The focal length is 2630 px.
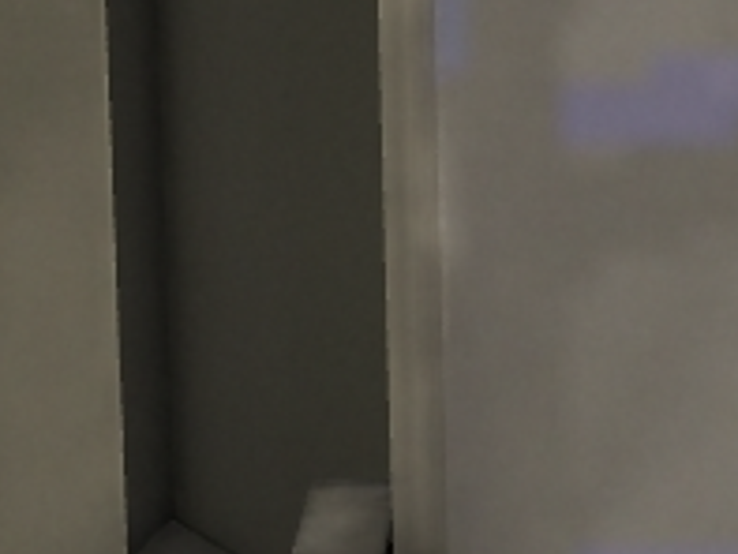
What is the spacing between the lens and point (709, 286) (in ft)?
0.455

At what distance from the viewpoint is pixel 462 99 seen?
0.132m

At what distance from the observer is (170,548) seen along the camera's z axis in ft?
1.950

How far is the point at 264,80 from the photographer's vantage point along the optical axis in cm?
53.3

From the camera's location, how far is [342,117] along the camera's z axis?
19.57 inches

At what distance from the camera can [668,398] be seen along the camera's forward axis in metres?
0.139

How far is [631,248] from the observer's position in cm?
13.7

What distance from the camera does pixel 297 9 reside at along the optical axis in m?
0.513
